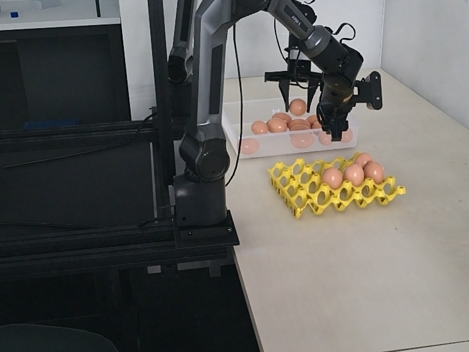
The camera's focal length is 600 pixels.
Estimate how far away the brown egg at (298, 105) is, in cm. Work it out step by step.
True size: about 4.2 cm
Edge pixels: (298, 98), (298, 116)
Size in the image = 116 - 98 = 18 px
Distance from the camera = focal length * true size / size in the image = 600 * 4.2 / 18 = 140.0 cm
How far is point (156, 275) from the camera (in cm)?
233.8
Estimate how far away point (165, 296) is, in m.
2.21
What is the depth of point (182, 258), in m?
1.07
